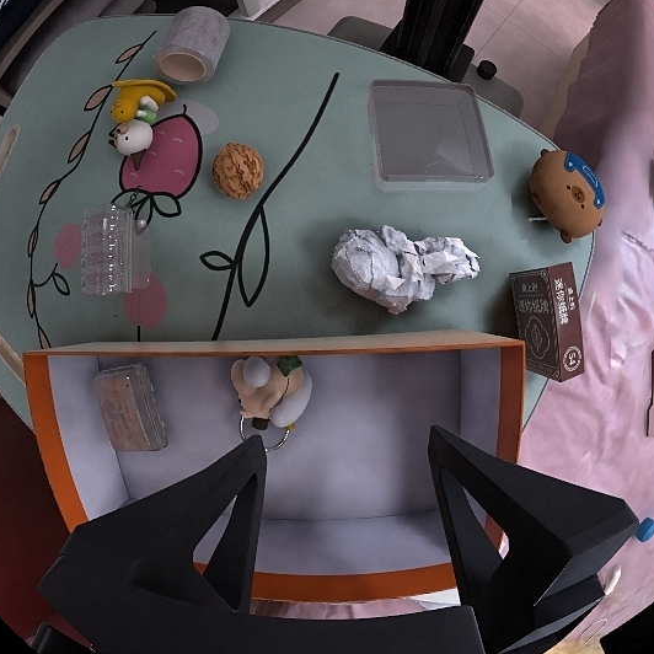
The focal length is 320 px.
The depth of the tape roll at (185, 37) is 0.12 m.
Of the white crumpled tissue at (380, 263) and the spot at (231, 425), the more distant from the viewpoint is the spot at (231, 425).
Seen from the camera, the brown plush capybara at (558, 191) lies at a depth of 0.14 m.
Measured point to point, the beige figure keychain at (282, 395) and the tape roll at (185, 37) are 0.22 m apart.
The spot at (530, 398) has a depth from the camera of 0.18 m.
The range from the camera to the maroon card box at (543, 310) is 0.14 m.
